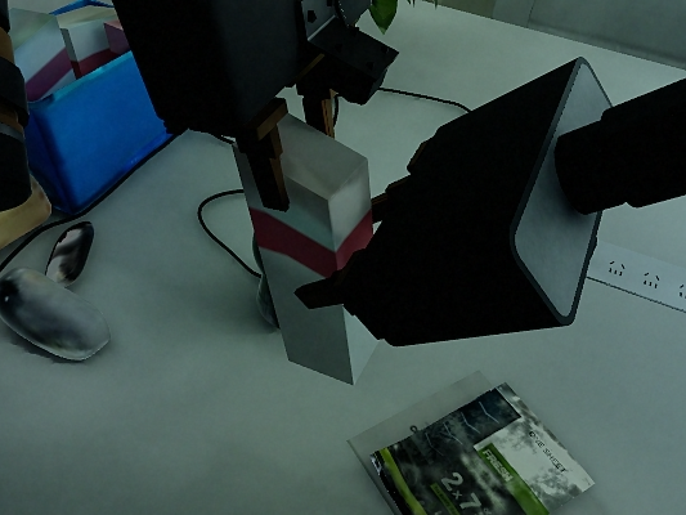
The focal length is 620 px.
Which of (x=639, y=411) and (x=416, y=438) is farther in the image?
(x=639, y=411)

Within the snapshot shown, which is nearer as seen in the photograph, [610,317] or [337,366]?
[337,366]

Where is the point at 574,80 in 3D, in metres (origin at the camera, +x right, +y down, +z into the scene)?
(0.107, -0.082, 0.282)

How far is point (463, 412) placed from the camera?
58.6cm

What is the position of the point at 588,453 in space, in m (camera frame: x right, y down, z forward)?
(0.233, 0.186, 0.578)

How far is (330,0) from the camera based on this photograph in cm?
27.6

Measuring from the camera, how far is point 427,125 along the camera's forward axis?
94.2 cm

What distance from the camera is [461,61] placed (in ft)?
3.54

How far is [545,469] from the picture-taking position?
543 millimetres

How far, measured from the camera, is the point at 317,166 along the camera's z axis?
328 mm

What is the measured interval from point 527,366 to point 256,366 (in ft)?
0.92

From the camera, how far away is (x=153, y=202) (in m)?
0.80

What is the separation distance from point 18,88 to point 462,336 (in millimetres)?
292

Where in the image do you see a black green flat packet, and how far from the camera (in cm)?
(482, 456), 55.3 cm

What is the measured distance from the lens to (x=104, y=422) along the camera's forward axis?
1.937 ft

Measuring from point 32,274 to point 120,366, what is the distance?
130mm

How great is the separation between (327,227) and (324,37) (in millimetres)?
97

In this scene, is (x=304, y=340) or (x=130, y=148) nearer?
(x=304, y=340)
